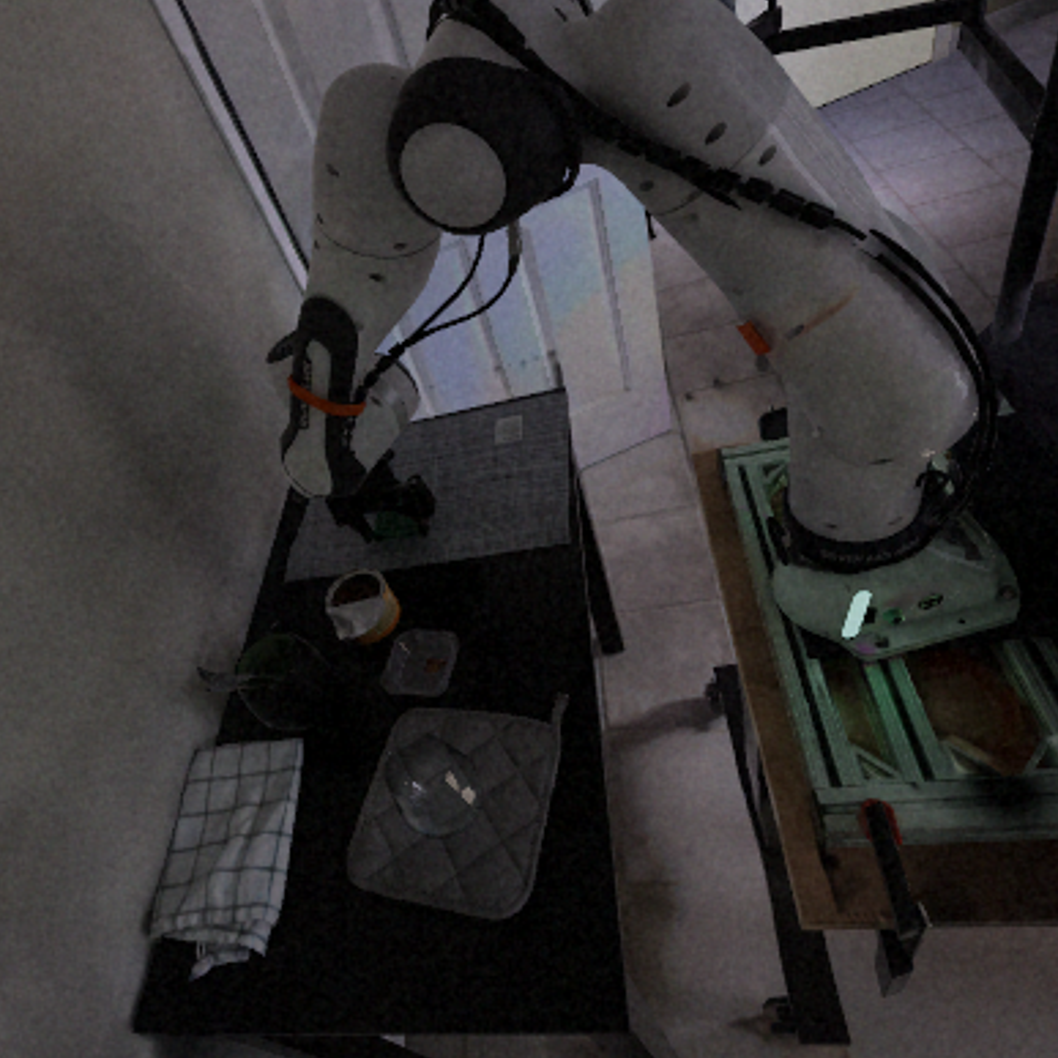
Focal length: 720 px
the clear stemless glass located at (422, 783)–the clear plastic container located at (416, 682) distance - 14.9 cm.
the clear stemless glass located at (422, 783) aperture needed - 10.6 cm.
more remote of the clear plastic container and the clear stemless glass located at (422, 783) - The clear plastic container.
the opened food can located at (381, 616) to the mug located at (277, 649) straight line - 13.9 cm.
